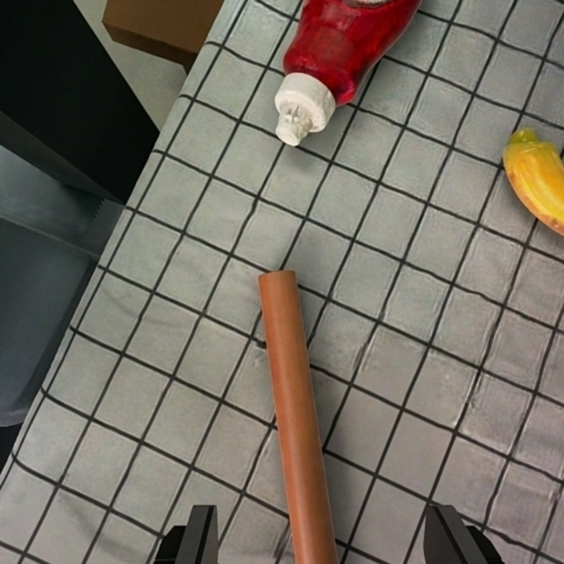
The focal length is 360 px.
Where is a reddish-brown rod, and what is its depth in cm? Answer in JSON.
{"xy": [304, 492], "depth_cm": 21.8}
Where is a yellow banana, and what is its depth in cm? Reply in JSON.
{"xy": [545, 196], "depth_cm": 24.1}
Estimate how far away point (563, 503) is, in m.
0.239
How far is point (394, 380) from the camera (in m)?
0.250
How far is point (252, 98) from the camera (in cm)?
27.5
